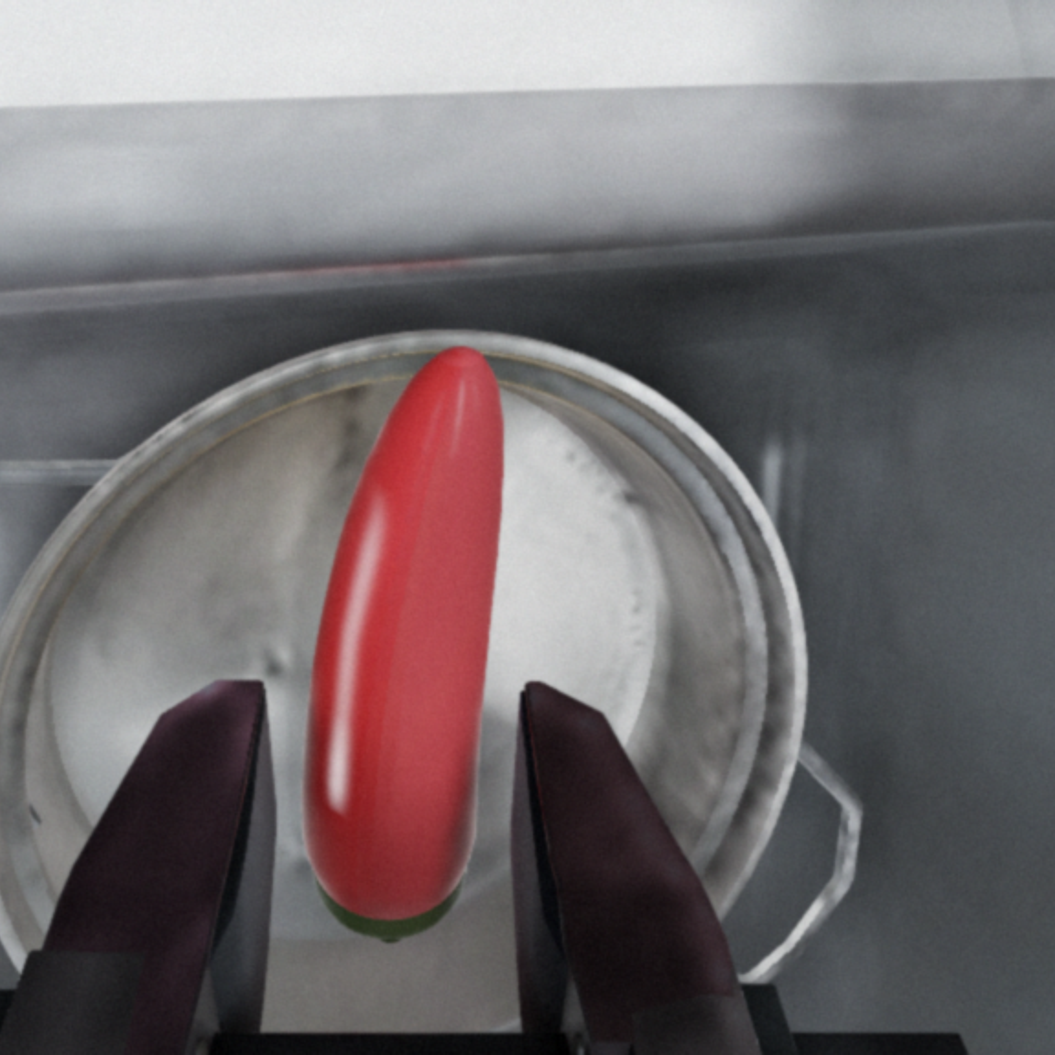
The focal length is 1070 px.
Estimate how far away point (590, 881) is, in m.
0.095
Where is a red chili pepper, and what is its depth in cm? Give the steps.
Location: (400, 706)
Opposite edges: (316, 635), (488, 649)
Size in pixels = √((488 - 316)² + (649 - 635)²) = 173 px
Actual size ≈ 1.9 cm
Depth = focal length · actual size / size in pixels = 1070 · 1.9 / 173 = 11.8 cm
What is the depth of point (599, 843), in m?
0.099
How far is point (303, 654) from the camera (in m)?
0.143
